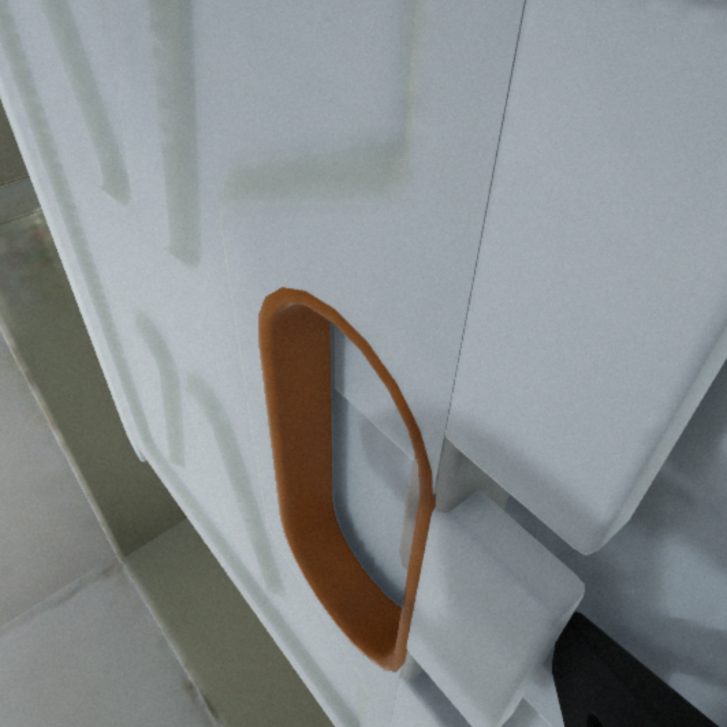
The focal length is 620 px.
Seen from the camera, pixel (405, 468) lies at a depth of 5.4 in.
Judging by eye, pixel (115, 316) is 9.4 in from the camera.
From the viewpoint of this photo, pixel (355, 40) is 2.6 in away.
